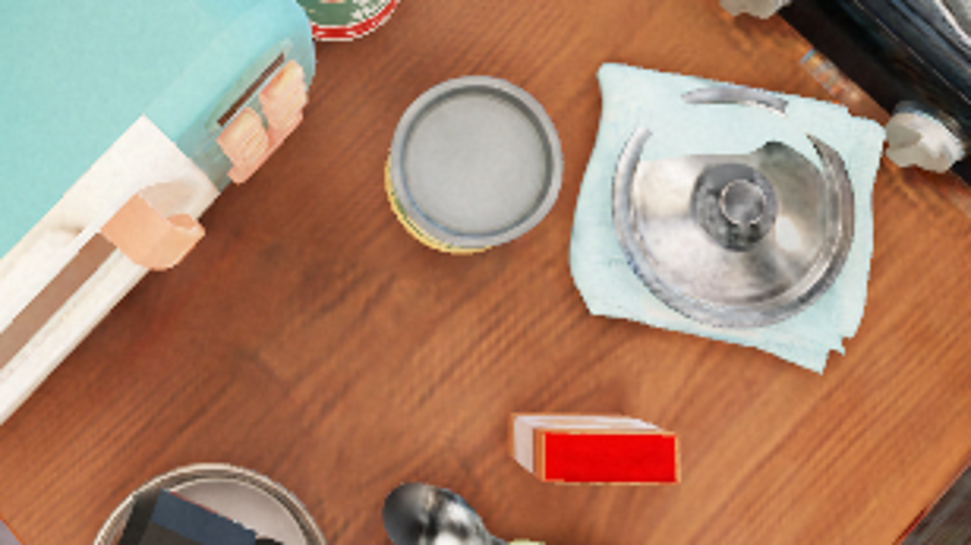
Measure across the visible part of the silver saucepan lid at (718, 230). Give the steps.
True size ≈ 9.8 cm
Endpoints: (615, 228), (854, 233)
Size in pixels = sqrt((854 - 615)^2 + (233 - 228)^2) = 239 px
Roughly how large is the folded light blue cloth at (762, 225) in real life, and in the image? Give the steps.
True size ≈ 12.4 cm
Endpoints: (577, 195), (872, 244)
Size in pixels = sqrt((872 - 577)^2 + (244 - 195)^2) = 299 px
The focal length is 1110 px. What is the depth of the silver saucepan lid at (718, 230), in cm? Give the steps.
Depth = focal length * true size / size in pixels = 1110 * 9.8 / 239 = 45.5 cm
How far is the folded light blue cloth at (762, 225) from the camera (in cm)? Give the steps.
Depth = focal length * true size / size in pixels = 1110 * 12.4 / 299 = 46.0 cm
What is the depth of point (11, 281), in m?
0.321
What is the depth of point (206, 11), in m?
0.334
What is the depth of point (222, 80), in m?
0.333
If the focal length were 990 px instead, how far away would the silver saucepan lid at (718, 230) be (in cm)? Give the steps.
Depth = focal length * true size / size in pixels = 990 * 9.8 / 239 = 40.6 cm
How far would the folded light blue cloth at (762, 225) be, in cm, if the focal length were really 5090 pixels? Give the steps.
Depth = focal length * true size / size in pixels = 5090 * 12.4 / 299 = 211.1 cm
